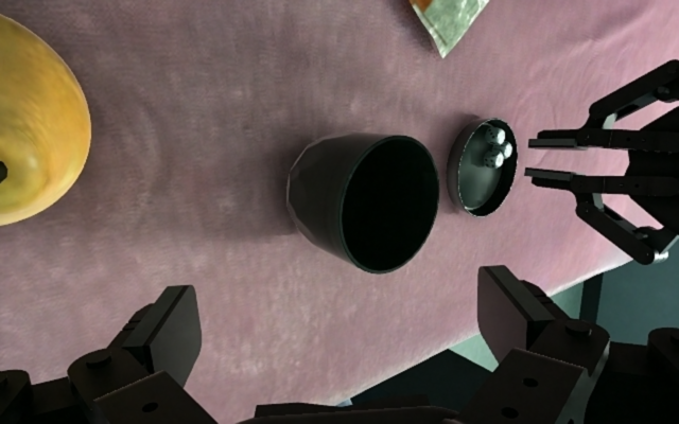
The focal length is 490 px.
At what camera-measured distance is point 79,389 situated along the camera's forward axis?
0.093 metres

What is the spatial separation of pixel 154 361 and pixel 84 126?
0.113 m

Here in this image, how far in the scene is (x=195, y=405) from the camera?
0.079m

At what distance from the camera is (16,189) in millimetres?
141

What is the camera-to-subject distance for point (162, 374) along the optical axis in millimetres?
88

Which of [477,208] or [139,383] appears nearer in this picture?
[139,383]

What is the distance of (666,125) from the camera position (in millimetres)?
304

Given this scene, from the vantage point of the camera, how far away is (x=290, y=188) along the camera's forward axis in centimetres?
27.6

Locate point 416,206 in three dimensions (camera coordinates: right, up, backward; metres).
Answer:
(0.046, 0.004, -0.295)

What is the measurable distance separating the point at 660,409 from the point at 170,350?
10.9 centimetres

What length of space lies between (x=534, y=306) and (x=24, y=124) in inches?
5.86

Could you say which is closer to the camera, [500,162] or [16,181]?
[16,181]

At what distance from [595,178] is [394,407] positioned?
30.5cm

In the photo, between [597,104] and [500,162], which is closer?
[597,104]

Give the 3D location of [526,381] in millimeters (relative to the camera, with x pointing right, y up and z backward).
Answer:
(31, -28, -81)

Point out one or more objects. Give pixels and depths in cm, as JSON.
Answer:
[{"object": "black container", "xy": [340, 180], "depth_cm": 24.0}]

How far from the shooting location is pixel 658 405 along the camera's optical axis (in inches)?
3.79

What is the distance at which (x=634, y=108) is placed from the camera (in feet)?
1.097
